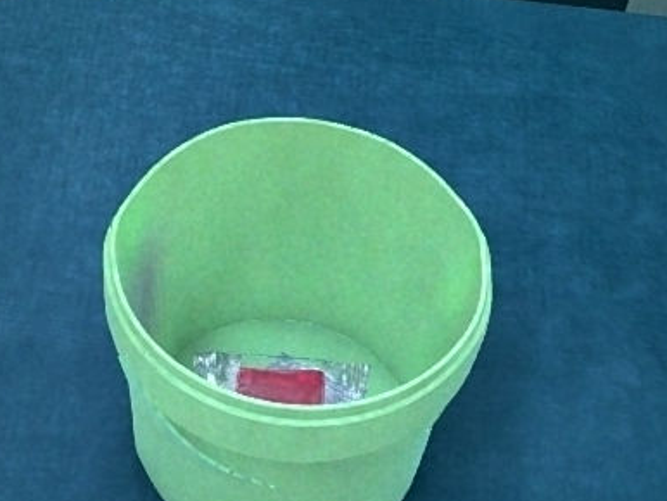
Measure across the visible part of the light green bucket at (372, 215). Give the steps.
Actual size ≈ 13.7 cm
Opposite edges: (105, 240), (440, 414)
Size in the image = √((440 − 105)² + (414 − 240)²) = 377 px
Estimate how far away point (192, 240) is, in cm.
68.3
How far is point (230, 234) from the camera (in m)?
0.693
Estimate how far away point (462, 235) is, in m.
0.639
